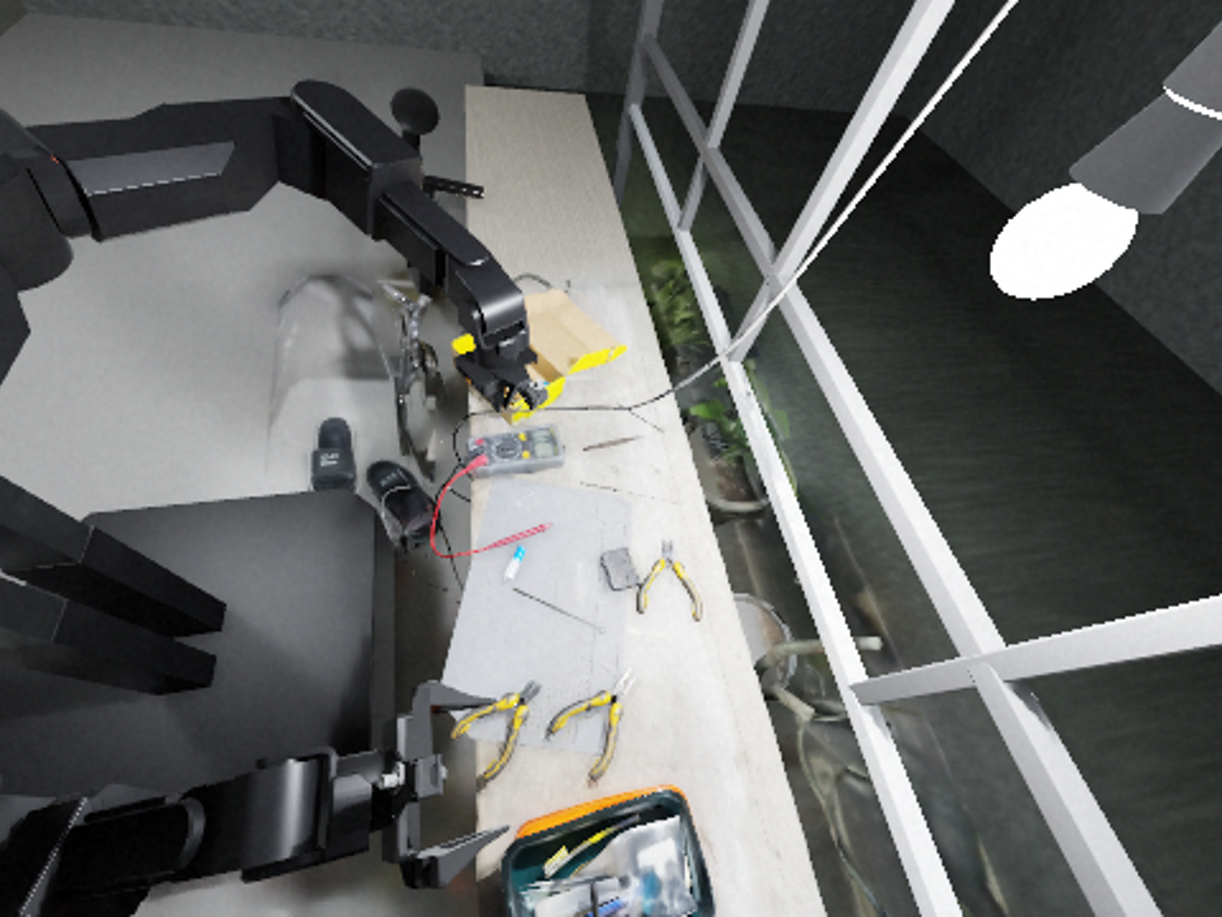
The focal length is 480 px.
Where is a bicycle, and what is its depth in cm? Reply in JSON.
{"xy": [411, 332], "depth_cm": 114.5}
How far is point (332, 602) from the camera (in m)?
0.926
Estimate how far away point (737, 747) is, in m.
0.604
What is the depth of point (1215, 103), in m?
0.207
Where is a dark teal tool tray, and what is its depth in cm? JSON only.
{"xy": [568, 834], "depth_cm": 53.0}
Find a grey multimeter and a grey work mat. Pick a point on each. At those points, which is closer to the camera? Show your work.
Grey multimeter: at (510, 447), depth ~ 75.7 cm
Grey work mat: at (477, 663), depth ~ 61.7 cm
Compare the depths: 61.7 < 75.7
Closer: grey work mat
